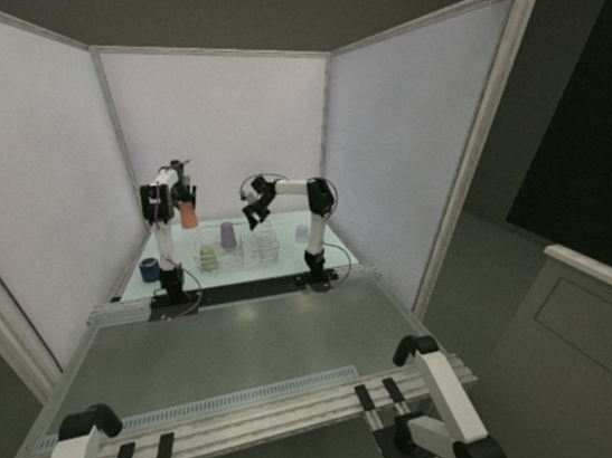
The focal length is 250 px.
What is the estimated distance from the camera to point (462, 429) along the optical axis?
43.8 centimetres

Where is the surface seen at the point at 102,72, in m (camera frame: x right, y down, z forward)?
(-1.035, -0.777, 1.158)

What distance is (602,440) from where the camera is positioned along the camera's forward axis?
2.097 ft

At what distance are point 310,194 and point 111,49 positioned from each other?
1.254m

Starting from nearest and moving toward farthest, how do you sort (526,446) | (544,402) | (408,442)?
(408,442), (544,402), (526,446)

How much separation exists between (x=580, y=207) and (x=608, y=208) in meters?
0.044

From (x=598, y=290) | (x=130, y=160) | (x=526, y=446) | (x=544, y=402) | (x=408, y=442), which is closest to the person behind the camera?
(x=408, y=442)

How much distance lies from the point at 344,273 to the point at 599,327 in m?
0.772

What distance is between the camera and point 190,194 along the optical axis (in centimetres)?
120.7

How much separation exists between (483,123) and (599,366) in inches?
24.55

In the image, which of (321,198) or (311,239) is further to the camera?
(311,239)

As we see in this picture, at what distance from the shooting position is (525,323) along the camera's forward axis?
0.764 meters

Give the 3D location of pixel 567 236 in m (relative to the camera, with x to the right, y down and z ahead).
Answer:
(0.605, 0.019, 0.670)

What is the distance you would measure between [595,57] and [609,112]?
120 millimetres

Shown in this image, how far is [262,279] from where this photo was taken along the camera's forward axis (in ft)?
3.763

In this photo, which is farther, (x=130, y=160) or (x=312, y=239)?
(x=130, y=160)

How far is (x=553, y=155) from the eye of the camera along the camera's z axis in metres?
0.679

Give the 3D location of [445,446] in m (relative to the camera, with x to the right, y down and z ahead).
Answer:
(0.237, 0.389, 0.473)

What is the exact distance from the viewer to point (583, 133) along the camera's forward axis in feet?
2.051

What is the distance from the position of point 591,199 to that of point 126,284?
1.565m

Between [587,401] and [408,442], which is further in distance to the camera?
[587,401]

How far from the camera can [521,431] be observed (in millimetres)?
806

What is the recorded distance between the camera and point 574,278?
0.654 meters
